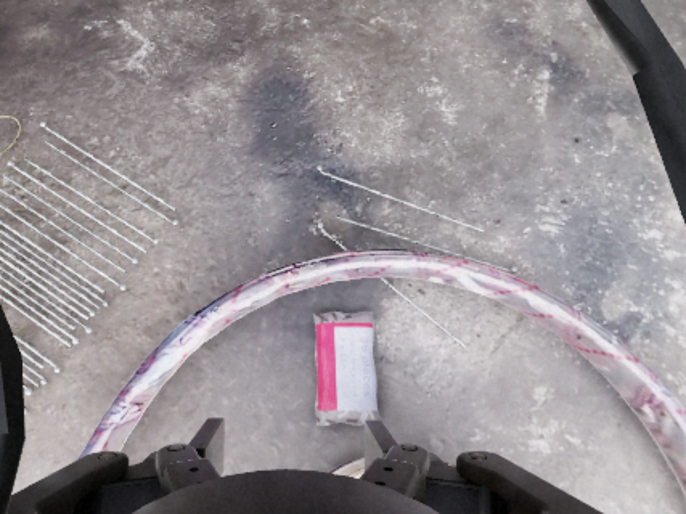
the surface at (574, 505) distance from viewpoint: 10.1 cm
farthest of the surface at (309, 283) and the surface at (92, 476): the surface at (309, 283)
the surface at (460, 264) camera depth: 33.5 cm
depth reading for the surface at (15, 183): 37.0 cm
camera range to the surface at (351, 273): 33.9 cm
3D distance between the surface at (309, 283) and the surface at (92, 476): 23.2 cm
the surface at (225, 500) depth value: 4.5 cm
